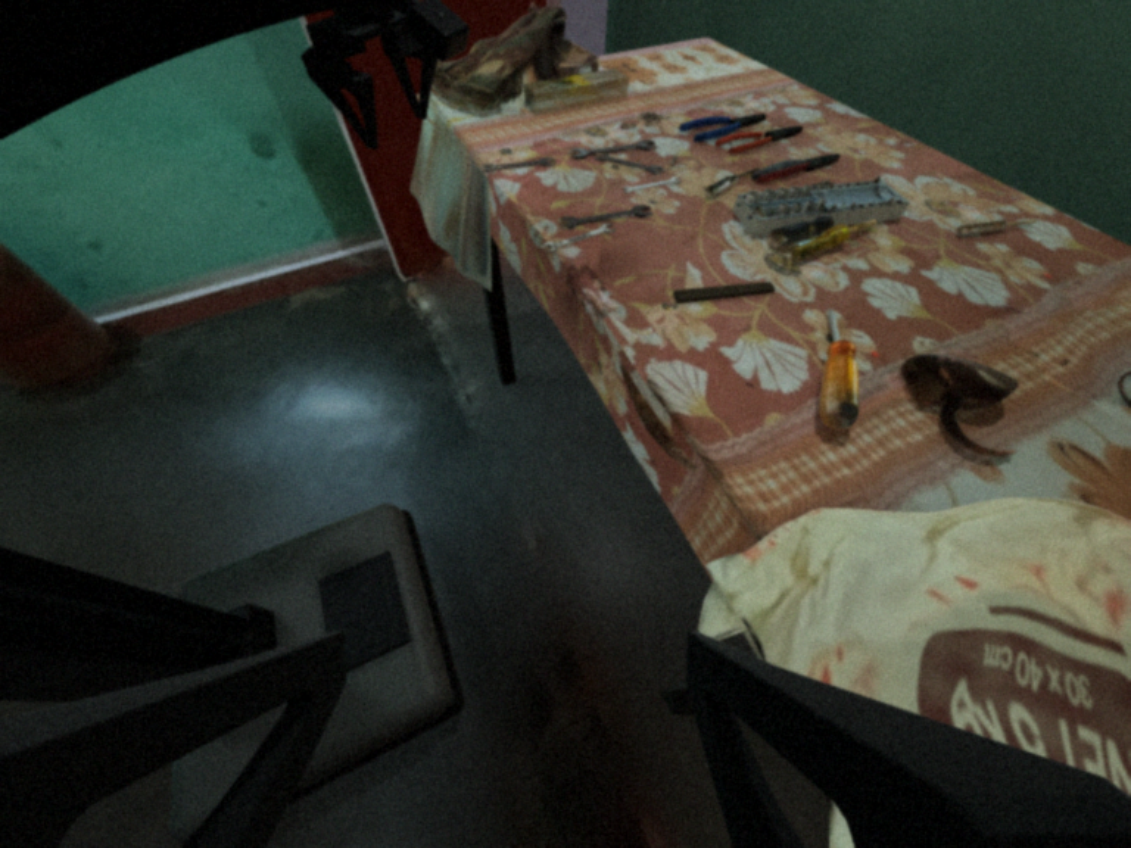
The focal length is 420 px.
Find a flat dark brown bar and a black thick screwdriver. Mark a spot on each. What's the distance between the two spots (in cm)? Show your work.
Flat dark brown bar: at (756, 289), depth ≈ 46.0 cm
Black thick screwdriver: at (826, 223), depth ≈ 50.8 cm
Offset in the image plane ≈ 14.3 cm
Depth offset = 50.8 − 46.0 = 4.8 cm
Total distance = √(offset in the image plane² + depth offset²) = √(14.3² + 4.8²) = 15.1 cm
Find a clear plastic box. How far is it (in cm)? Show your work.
Pixel: (600, 81)
Edge pixels: (524, 100), (628, 81)
Size in the image = √((628 − 524)² + (100 − 81)²) = 106 px
Physical size ≈ 18.7 cm
Distance = focal length × physical size ÷ size in the image = 420 × 18.7 ÷ 106 = 74.1 cm
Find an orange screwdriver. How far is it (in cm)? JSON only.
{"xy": [844, 401], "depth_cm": 34.6}
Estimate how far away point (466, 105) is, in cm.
71.9
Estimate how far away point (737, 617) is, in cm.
27.7
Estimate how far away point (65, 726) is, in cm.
5.3
